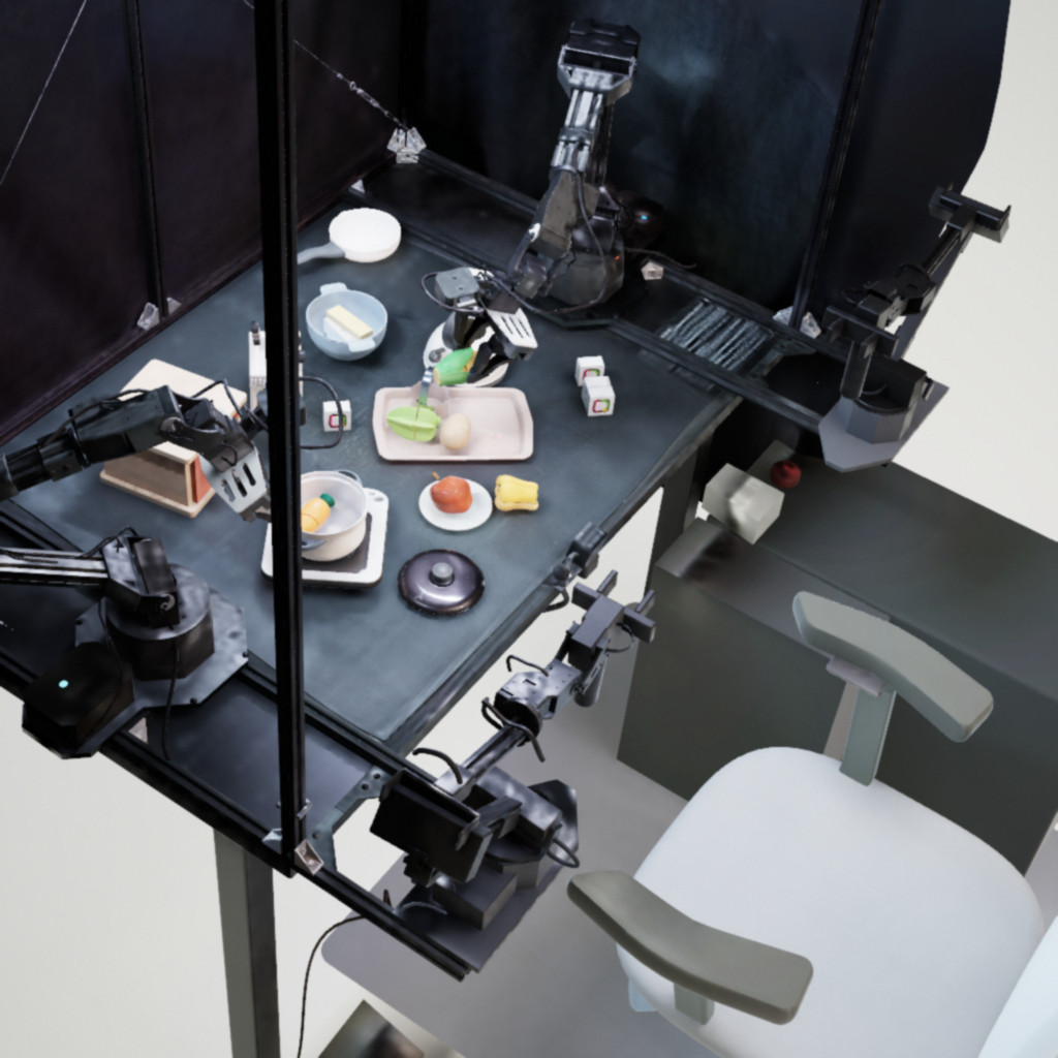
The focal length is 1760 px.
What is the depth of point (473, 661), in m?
2.21
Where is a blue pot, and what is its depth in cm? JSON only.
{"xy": [333, 294], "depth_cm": 261.0}
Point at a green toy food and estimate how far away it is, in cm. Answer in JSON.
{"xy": [413, 424], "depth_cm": 244.7}
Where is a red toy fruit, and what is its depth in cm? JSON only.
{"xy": [453, 488], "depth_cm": 234.6}
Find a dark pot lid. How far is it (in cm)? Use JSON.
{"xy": [426, 584], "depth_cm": 227.2}
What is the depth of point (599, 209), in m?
2.63
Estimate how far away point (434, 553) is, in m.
2.31
